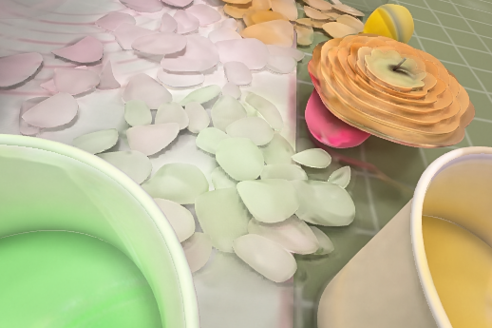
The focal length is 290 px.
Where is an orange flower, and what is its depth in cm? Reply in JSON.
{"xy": [421, 96], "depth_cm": 16.1}
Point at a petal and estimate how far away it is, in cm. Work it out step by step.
Position in the image: (265, 254)
Edges: (239, 237), (292, 275)
Size in the image = √((292 − 239)² + (275 − 237)²) = 65 px
Real size ≈ 3.0 cm
Distance from the camera = focal length × real size / size in the image = 290 × 3.0 / 65 = 13.4 cm
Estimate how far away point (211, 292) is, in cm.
13.0
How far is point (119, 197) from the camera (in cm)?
5.9
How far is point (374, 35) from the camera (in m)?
0.210
